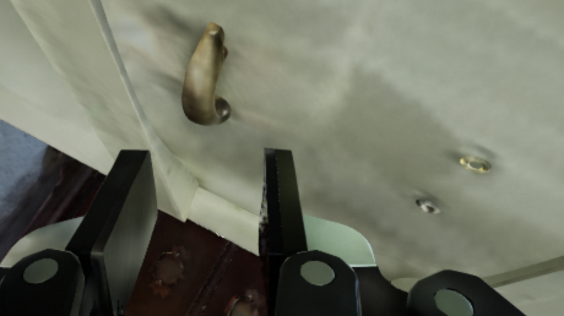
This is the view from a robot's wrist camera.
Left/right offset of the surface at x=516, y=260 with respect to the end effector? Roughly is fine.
The side-to-side move that centers the gripper on the surface at x=516, y=260 is 4 inches right.
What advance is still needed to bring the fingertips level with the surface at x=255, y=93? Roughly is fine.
Along where the gripper points, the separation between its tips and the surface at x=255, y=93 is 1 inch.
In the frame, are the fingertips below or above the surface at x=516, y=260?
In the frame, the fingertips are above the surface at x=516, y=260.
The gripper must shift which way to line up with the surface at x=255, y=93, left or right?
Measured against the claw, the surface at x=255, y=93 lies right.
